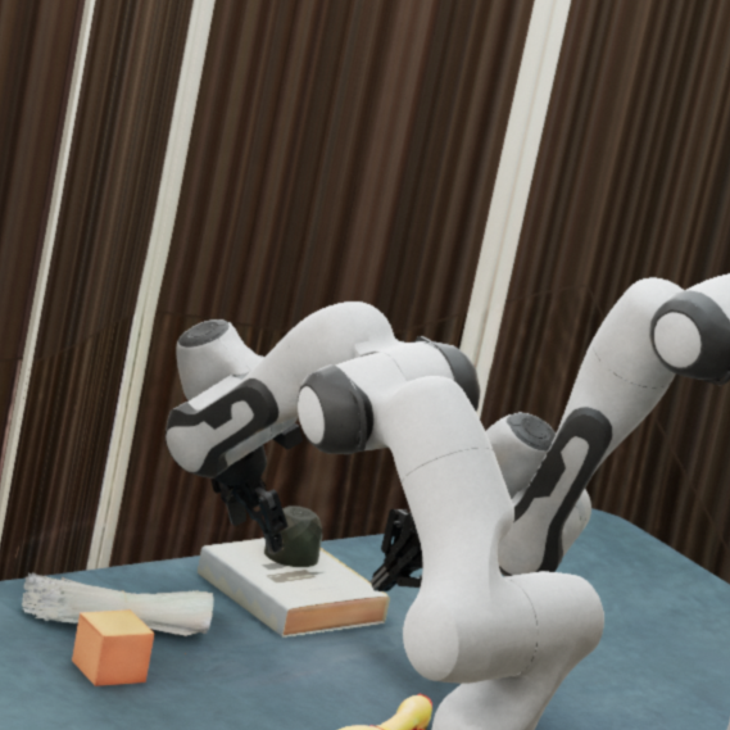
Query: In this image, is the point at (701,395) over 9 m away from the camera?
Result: no
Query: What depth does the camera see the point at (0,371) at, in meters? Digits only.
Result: 4.67
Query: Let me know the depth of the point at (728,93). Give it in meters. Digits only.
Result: 4.99
